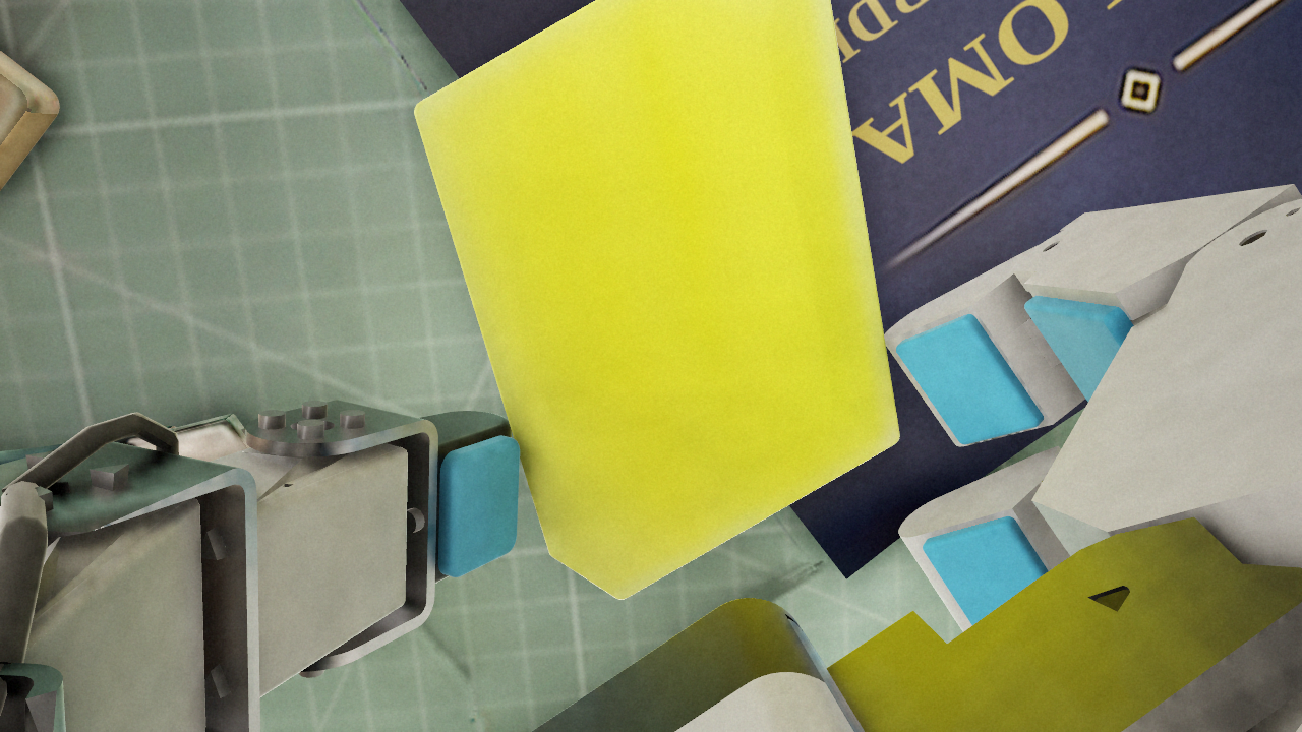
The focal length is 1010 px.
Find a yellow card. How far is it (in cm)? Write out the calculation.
Location: (684, 184)
Edge pixels: (483, 338), (865, 221)
Span in pixels = √((865 - 483)² + (338 - 221)²) = 400 px
Actual span ≈ 7.0 cm
Distance = focal length · actual span / span in pixels = 1010 · 7.0 / 400 = 17.7 cm
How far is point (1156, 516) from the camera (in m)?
0.069
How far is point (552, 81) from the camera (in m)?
0.163
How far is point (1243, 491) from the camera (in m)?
0.065
